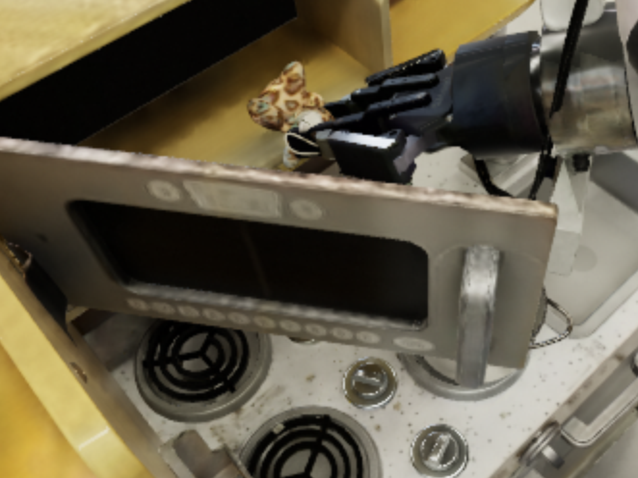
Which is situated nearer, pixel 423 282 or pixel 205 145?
pixel 423 282

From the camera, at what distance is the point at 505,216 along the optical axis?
0.33 metres

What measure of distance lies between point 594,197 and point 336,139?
1.792 ft

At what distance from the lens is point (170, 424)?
0.73 metres

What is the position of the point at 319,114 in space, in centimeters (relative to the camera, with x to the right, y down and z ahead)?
(0.1, -8.4, 51.0)

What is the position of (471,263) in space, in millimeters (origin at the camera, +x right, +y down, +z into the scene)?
(73, 12, 354)

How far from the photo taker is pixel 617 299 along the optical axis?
0.74m

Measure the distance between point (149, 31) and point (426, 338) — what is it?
0.33 meters

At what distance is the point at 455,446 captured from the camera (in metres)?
0.67

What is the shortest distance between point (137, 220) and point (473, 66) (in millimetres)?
209

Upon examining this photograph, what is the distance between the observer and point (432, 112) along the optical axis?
0.45 metres

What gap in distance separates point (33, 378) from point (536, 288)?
23.6cm

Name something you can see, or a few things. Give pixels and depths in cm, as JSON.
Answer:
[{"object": "microwave door", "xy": [417, 282], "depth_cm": 41.4}, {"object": "plush toy", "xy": [290, 97], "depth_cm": 51.7}]

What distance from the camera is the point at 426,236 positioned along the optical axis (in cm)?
36.2

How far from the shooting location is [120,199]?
1.313 feet

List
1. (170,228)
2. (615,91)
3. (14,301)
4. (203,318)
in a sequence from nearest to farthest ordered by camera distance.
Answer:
(14,301)
(615,91)
(170,228)
(203,318)

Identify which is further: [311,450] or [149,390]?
[149,390]

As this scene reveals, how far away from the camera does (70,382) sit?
25.0cm
